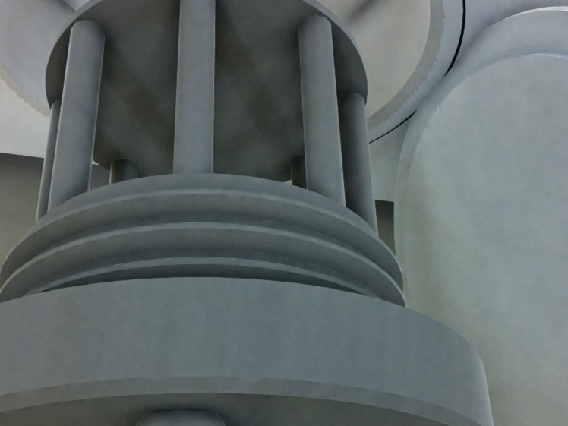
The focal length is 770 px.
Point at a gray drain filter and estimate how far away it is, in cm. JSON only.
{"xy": [225, 313], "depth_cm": 6.2}
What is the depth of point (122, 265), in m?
0.074
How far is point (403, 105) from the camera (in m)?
0.188
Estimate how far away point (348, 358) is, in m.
0.064
